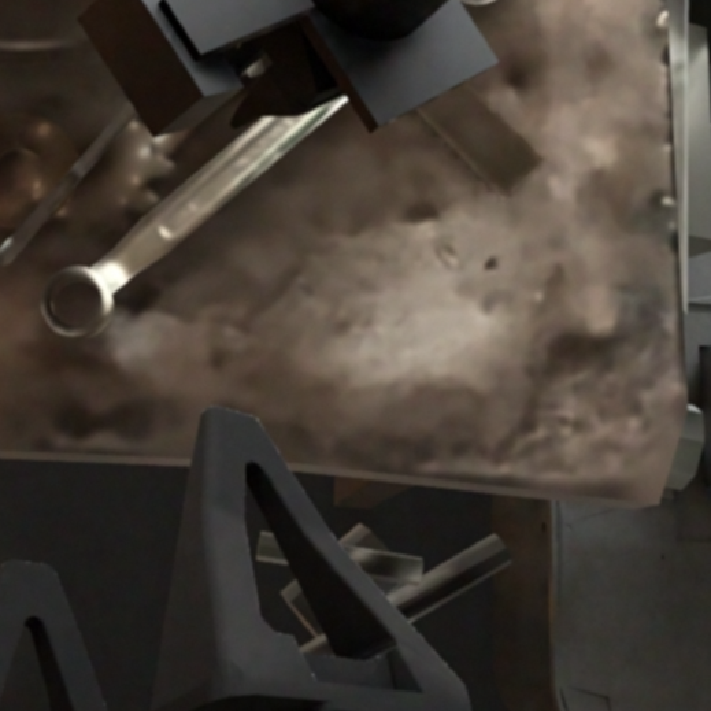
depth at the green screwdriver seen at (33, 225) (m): 0.475
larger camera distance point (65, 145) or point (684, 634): point (684, 634)
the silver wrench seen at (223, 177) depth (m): 0.487
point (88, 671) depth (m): 0.317
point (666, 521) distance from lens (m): 0.966
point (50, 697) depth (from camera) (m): 0.313
